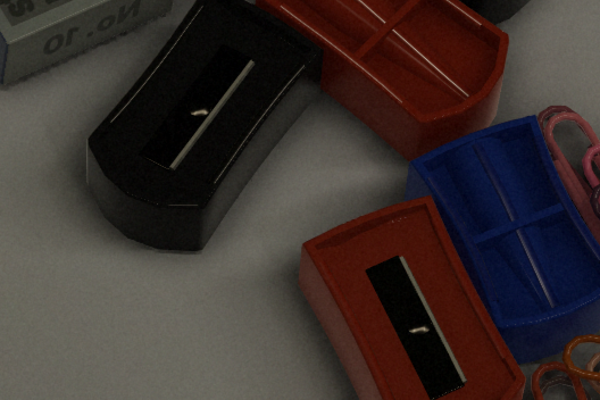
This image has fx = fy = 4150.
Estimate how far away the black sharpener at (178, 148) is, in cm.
59.5
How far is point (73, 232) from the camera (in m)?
0.596
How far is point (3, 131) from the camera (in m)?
0.603
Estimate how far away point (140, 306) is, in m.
0.590
